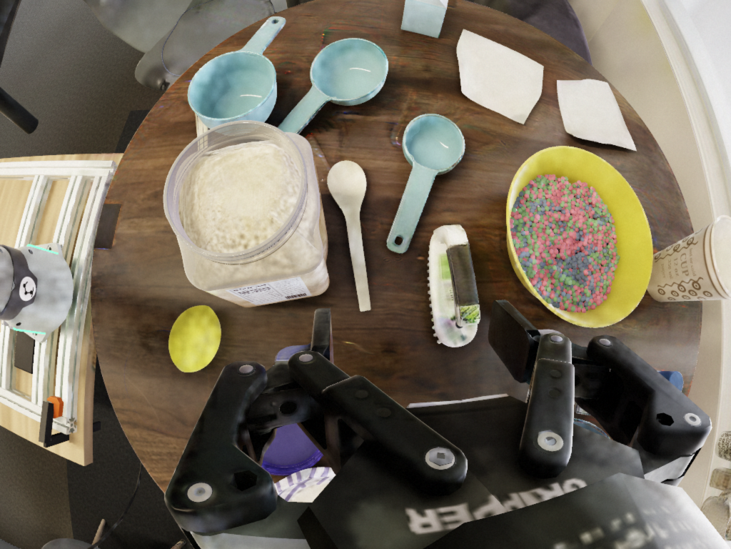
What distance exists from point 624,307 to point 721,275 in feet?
0.534

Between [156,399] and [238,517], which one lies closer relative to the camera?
[238,517]

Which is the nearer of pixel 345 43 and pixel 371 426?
pixel 371 426

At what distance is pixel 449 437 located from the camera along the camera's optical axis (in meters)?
0.083

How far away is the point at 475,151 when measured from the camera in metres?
0.382

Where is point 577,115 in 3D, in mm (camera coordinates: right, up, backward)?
(274, 206, -403)

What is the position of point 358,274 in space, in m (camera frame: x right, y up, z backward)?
(-0.006, 0.000, -0.343)

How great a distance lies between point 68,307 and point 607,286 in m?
0.794

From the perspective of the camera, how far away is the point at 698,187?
0.655 meters

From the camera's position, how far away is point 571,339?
0.348m

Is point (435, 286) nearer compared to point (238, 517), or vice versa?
point (238, 517)

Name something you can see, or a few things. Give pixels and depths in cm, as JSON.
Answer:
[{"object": "large teal measuring cup", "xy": [215, 94], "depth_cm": 36.1}, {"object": "medium teal measuring cup", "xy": [353, 60], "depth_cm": 37.8}, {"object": "cream flat sheet", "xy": [516, 91], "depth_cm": 40.2}, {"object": "small teal measuring cup", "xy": [427, 146], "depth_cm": 37.3}, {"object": "yellow bowl", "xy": [554, 159], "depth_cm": 32.7}, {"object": "large wooden spoon", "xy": [342, 175], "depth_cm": 36.2}]

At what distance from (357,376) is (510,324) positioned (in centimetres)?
7.7

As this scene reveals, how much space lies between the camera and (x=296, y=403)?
11.1cm

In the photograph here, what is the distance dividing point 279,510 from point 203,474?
0.018 m

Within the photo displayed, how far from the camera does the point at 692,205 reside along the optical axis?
26.72 inches

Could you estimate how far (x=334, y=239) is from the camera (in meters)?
0.354

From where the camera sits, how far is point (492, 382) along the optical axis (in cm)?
33.6
